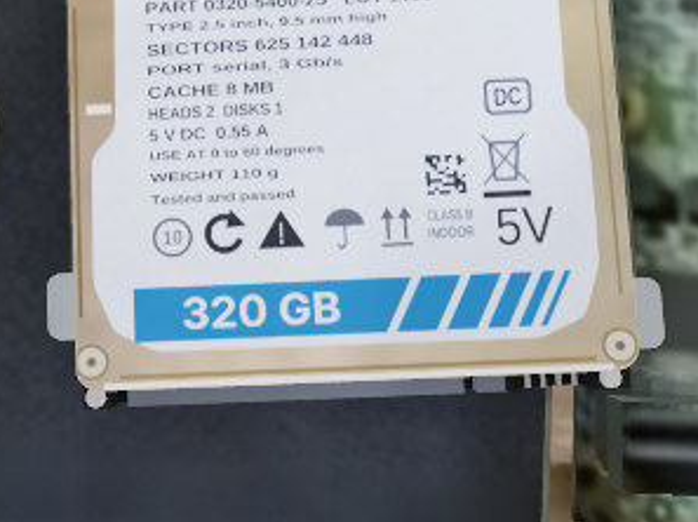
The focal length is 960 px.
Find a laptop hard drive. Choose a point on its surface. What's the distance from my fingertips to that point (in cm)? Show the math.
Where the fingertips would meet: at (352, 87), depth ~ 10.9 cm
Laptop hard drive: at (351, 226), depth ~ 12.1 cm
Forward = object depth - fingertip depth = 12.1 - 10.9 = 1.2 cm
Right of the fingertips ~ 0.1 cm
Down from the fingertips ~ 1.7 cm
Total distance = sqrt(forward**2 + right**2 + down**2) = sqrt(1.2**2 + 0.1**2 + 1.7**2) = 2.1 cm
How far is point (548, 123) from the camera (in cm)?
12.2
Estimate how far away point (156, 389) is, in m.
0.125
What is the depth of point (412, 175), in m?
0.121
